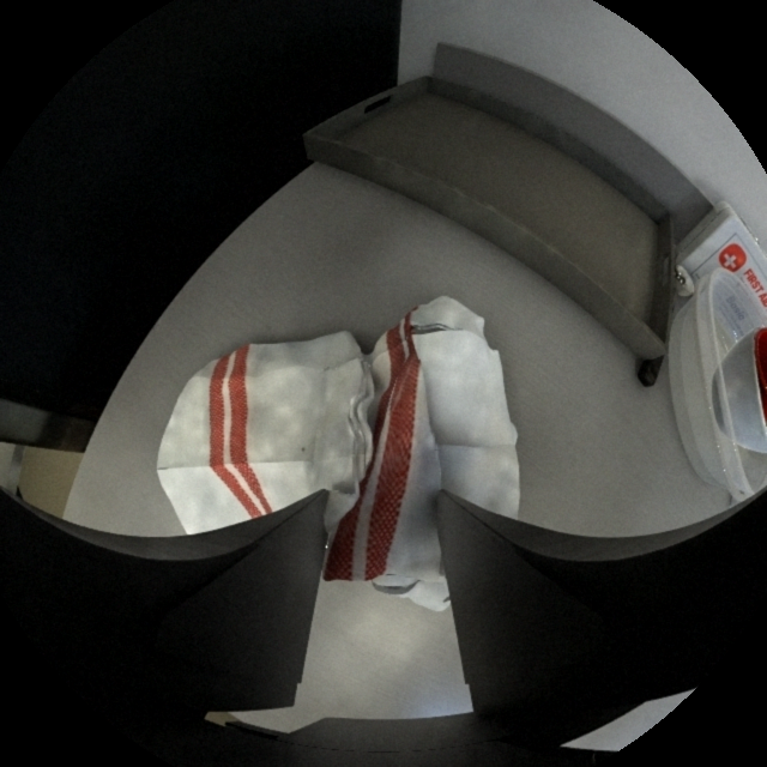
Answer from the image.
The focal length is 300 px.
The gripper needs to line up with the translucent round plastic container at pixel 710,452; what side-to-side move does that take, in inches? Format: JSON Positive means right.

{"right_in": 11.9}

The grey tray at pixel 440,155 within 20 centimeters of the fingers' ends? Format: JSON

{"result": false}

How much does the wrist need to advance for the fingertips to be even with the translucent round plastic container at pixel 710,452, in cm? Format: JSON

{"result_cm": 2.7}

